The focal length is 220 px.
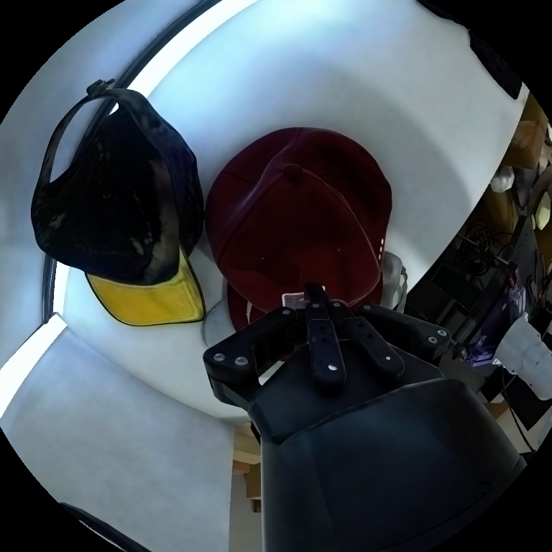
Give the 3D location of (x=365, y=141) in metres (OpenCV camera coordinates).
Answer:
(0.102, -0.153, 0.199)

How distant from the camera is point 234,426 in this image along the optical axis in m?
0.40

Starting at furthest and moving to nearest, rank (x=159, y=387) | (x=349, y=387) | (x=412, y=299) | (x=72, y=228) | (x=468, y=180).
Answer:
(x=412, y=299) > (x=159, y=387) > (x=468, y=180) > (x=72, y=228) > (x=349, y=387)

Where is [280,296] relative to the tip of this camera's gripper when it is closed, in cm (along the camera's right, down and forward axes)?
(-2.4, 0.4, 2.0)

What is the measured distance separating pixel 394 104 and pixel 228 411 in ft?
1.90

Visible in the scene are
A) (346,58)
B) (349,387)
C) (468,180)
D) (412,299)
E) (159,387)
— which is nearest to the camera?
(349,387)

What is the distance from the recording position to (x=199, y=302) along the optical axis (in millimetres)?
230

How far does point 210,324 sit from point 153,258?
0.12m

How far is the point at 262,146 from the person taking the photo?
0.18 meters

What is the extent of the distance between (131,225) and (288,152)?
0.664 ft

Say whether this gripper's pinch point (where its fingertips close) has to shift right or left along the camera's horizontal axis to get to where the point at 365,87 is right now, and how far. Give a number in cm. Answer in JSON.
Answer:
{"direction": "right", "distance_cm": 7.7}

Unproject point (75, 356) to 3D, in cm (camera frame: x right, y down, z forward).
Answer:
(-37.6, 15.0, 26.1)

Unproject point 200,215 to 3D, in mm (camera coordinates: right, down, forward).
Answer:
(-71, -56, 188)

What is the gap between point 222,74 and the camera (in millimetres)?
161

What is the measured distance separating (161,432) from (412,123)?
61.5 centimetres

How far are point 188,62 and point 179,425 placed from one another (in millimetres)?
567

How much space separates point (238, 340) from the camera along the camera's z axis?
9.4cm

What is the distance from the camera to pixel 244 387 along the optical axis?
0.08 meters

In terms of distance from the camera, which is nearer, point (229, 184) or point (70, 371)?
point (229, 184)

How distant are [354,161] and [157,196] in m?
0.21

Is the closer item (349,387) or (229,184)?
(349,387)

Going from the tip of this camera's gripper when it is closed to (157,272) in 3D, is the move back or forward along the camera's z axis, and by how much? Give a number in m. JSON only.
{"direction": "forward", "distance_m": 0.076}

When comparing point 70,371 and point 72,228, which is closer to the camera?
point 72,228

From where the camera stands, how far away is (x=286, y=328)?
11.6 cm

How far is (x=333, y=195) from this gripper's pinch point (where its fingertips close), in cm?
7.9

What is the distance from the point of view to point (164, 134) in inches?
4.66

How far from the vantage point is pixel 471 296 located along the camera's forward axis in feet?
1.50
